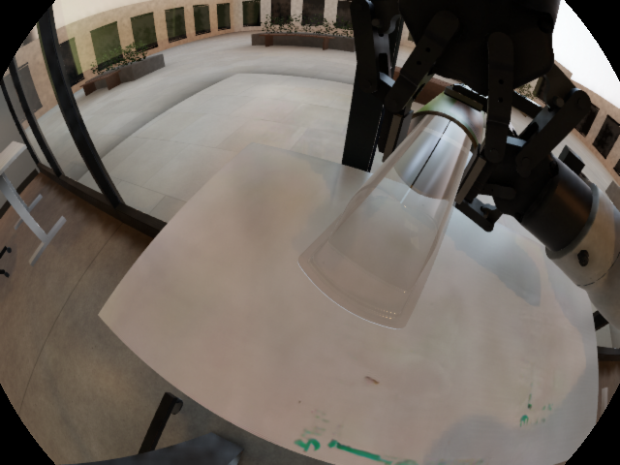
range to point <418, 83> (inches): 3.8
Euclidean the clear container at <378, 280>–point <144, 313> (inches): 10.1
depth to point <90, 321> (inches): 31.6
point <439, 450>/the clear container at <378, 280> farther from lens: point <439, 450>
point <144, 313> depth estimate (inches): 8.5
